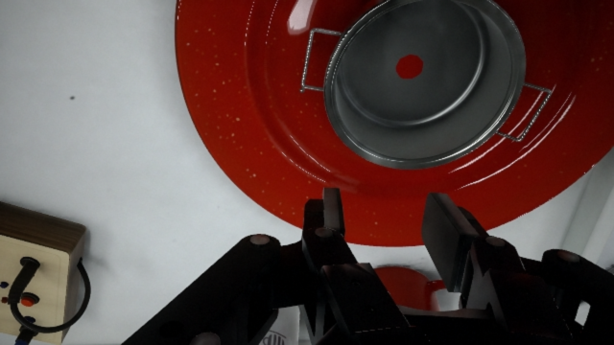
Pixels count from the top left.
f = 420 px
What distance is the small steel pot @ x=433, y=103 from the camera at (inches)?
9.9
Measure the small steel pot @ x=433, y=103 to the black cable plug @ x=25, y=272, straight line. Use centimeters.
31.1
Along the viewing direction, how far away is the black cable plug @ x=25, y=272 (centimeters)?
30.6
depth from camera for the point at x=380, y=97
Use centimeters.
25.1
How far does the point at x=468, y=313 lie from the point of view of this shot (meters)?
0.095
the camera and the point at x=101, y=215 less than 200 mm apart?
No
